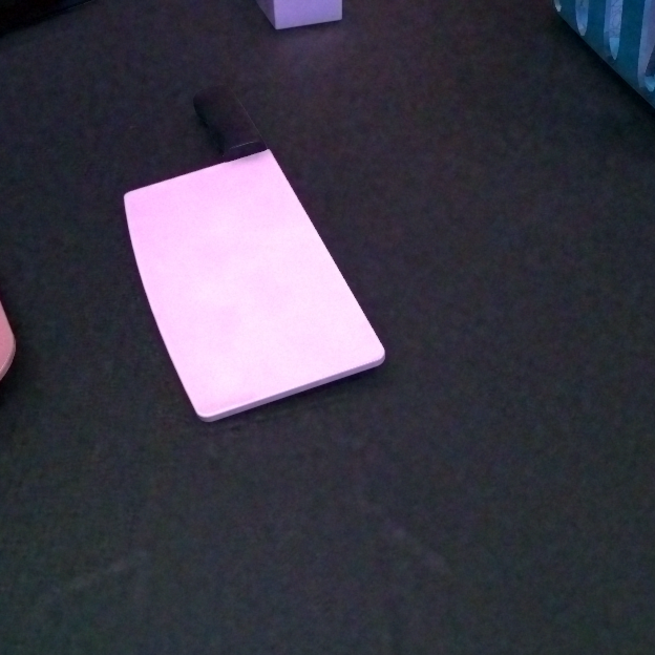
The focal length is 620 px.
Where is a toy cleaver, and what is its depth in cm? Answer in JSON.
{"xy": [273, 326], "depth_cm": 15.5}
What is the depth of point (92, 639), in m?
0.109
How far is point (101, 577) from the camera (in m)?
0.117
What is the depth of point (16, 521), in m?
0.127
